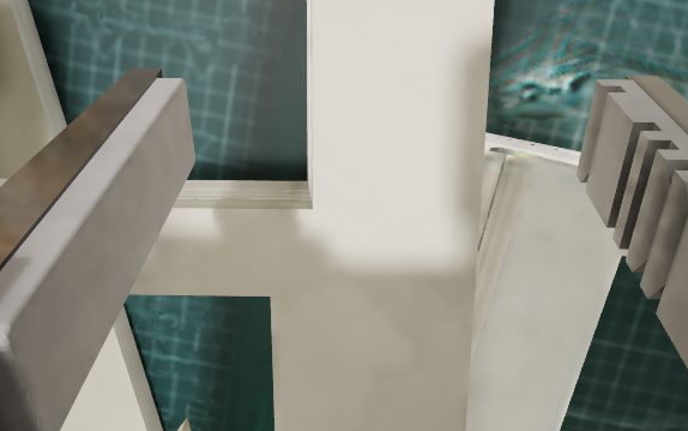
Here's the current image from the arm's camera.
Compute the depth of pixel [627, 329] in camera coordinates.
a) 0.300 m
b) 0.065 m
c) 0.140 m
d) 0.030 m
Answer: a) 0.300 m
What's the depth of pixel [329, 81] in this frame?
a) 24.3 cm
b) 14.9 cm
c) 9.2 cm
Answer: c) 9.2 cm
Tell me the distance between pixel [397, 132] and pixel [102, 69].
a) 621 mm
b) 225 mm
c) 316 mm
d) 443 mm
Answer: b) 225 mm
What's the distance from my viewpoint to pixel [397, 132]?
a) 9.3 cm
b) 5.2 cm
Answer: a) 9.3 cm
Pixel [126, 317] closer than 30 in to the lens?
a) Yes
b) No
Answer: a) Yes
